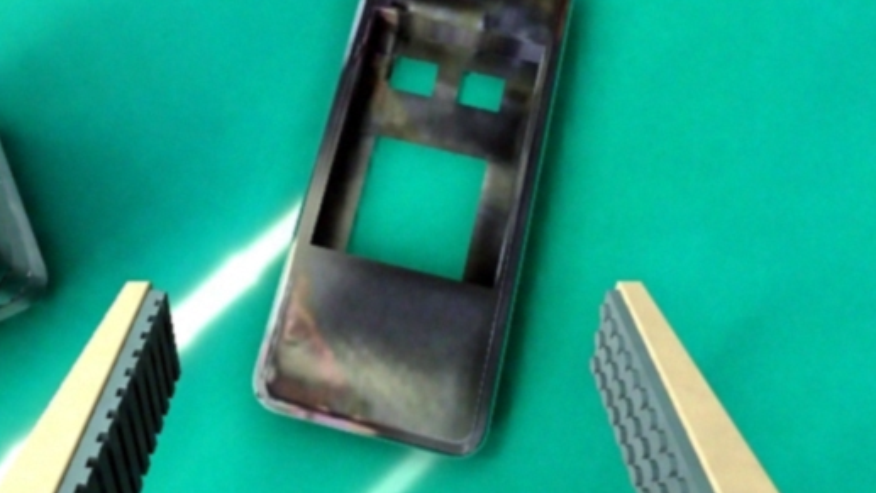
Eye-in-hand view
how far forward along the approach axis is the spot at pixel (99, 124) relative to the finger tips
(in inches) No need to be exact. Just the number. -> 3
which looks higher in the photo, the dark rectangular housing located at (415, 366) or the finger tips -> the finger tips
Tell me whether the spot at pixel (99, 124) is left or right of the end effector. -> left
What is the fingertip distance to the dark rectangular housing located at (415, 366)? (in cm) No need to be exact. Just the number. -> 3
